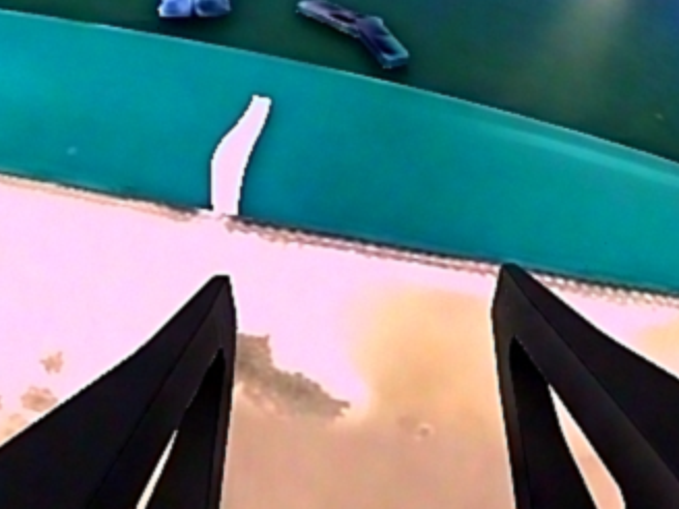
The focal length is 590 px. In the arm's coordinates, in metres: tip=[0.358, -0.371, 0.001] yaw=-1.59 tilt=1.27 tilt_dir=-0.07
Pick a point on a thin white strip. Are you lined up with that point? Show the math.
Thin white strip: pixel (237, 145)
Where the gripper would land if lowered vertically: (322, 393)
Gap right in the picture: about -0.034 m
Gap up in the picture: about 0.096 m
Picture right, in the arm's axes = (cos(yaw), sin(yaw)) = (cos(-1.59), sin(-1.59)) = (-0.019, -1.000)
Picture up, in the arm's axes = (-sin(yaw), cos(yaw)) = (1.000, -0.019)
Move = gap right * picture right + gap up * picture up = -0.034 * (-0.019, -1.000) + 0.096 * (1.000, -0.019) = (0.097, 0.032) m
Goal = tip + move = (0.358, -0.371) + (0.097, 0.032) = (0.455, -0.339) m
Distance to move = sqrt(0.097^2 + 0.032^2) = 0.102 m
Lined up (within 0.02 m)? 0.102 >= 0.02, so no
